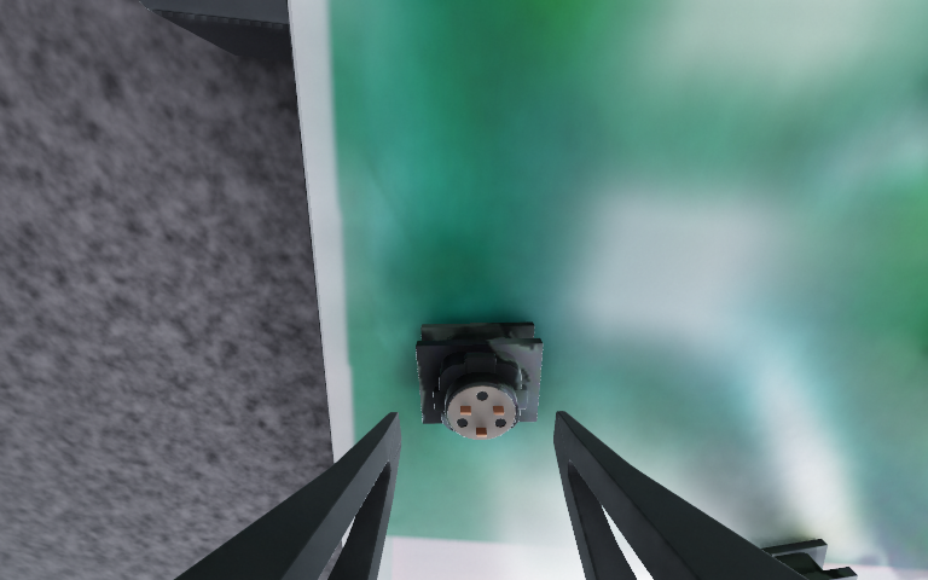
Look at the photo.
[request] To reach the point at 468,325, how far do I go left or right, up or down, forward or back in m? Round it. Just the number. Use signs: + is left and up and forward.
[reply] 0.00, 0.02, 0.04
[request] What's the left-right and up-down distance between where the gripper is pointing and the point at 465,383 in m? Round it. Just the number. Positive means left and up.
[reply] 0.00, 0.01
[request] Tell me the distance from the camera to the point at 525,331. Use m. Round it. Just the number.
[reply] 0.14
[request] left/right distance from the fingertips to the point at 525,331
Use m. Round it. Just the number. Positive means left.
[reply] -0.02
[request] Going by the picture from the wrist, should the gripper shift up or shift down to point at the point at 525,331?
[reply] up
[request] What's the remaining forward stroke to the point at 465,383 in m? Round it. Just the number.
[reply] 0.01
